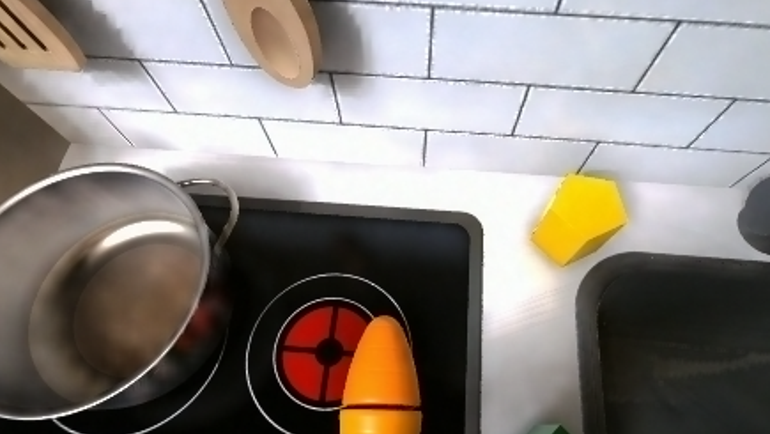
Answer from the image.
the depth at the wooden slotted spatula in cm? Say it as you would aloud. Seventeen centimetres
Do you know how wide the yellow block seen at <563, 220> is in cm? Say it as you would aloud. Five centimetres
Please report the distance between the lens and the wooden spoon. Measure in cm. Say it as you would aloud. Fourteen centimetres
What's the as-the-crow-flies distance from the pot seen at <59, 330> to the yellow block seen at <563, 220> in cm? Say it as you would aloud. Twenty-eight centimetres
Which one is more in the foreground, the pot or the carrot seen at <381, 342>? The carrot
